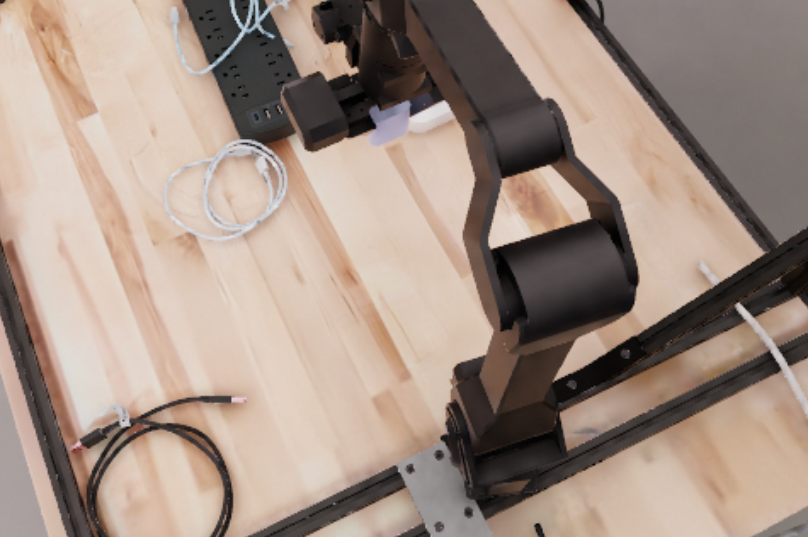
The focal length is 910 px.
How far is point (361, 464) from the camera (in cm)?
86.7
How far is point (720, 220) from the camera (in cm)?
96.5
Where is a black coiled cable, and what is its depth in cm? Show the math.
Location: (218, 463)
Opposite edges: (86, 494), (231, 479)
Span in pixels = √((231 - 86)² + (494 - 479)²) = 146 px
True span ≈ 13.7 cm
Depth = focal length × true span / span in pixels = 910 × 13.7 / 146 = 85.4 cm
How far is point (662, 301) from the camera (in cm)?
92.6
